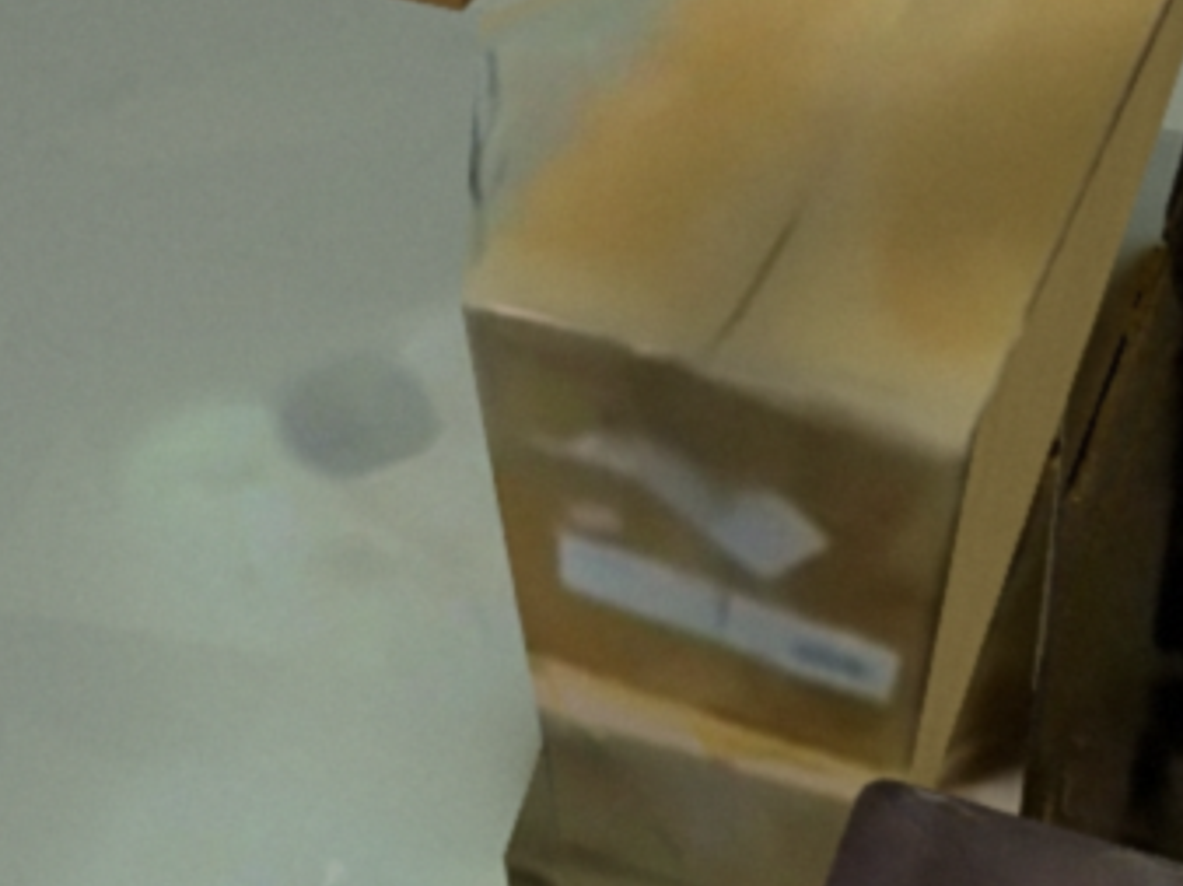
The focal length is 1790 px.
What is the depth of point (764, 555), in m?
0.74
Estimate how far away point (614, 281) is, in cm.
70.6
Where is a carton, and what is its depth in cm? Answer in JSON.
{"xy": [680, 271], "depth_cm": 70.8}
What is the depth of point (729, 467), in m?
0.71
